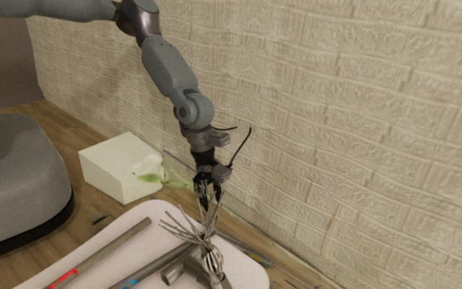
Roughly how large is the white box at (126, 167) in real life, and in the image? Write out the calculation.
Actual size ≈ 31.5 cm
Edge pixels: (88, 183), (160, 154)
Size in pixels = sqrt((160 - 88)^2 + (183 - 154)^2) = 78 px
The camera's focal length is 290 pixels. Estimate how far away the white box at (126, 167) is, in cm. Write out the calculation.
Depth = focal length * actual size / size in pixels = 290 * 31.5 / 78 = 117.1 cm
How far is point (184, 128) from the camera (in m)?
0.80
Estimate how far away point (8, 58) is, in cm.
170.4
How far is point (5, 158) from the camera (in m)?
0.87
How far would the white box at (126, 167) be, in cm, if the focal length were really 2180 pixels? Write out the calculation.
Depth = focal length * actual size / size in pixels = 2180 * 31.5 / 78 = 880.4 cm
